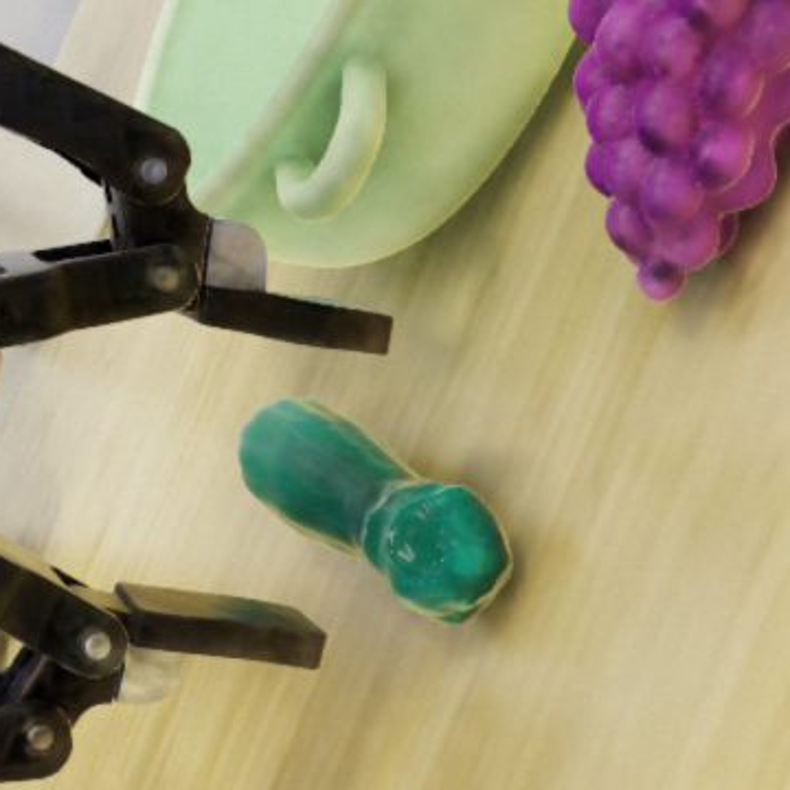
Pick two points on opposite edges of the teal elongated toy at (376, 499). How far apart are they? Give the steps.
True size ≈ 2.2 cm
Endpoints: (341, 552), (403, 462)
Apparent size = sqrt((403 - 341)^2 + (552 - 462)^2) = 109 px
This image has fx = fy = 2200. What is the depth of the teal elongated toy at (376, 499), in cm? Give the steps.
Depth = focal length * true size / apparent size = 2200 * 2.2 / 109 = 44.4 cm
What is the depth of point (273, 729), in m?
0.473
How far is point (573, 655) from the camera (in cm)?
37.0
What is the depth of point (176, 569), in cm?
56.9
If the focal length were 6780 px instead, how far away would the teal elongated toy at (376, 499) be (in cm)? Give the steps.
Depth = focal length * true size / apparent size = 6780 * 2.2 / 109 = 136.8 cm
